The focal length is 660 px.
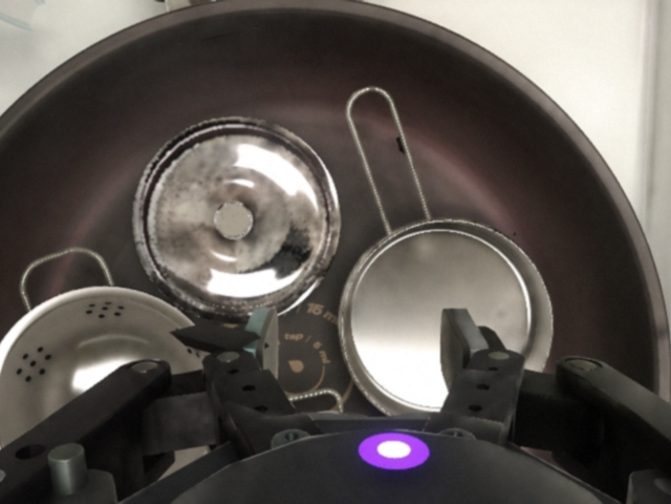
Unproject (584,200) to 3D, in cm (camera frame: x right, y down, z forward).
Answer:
(10.7, -2.2, 28.4)

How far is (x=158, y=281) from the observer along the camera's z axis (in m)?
0.310

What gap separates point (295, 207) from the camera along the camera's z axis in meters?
0.304

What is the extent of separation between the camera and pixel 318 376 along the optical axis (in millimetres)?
319

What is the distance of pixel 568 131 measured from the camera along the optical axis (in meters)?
0.266

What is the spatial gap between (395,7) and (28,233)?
0.658 feet

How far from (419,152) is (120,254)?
0.150 metres

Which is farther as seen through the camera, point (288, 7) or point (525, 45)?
point (525, 45)

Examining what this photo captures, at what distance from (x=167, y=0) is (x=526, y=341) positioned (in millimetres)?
222

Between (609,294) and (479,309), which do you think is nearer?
(609,294)

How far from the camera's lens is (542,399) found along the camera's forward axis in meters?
0.149

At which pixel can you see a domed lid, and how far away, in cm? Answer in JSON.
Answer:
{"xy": [212, 225], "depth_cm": 30.4}

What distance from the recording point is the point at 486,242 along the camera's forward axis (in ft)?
1.040

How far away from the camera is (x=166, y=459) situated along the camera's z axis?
0.152 meters

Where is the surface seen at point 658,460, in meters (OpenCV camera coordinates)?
(0.059, 0.038, 0.119)

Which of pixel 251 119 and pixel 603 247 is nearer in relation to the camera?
pixel 603 247

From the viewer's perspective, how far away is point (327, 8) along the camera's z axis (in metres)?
0.261

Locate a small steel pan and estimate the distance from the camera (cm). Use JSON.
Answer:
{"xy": [391, 300], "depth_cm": 31.8}

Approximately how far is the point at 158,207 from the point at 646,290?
213 millimetres
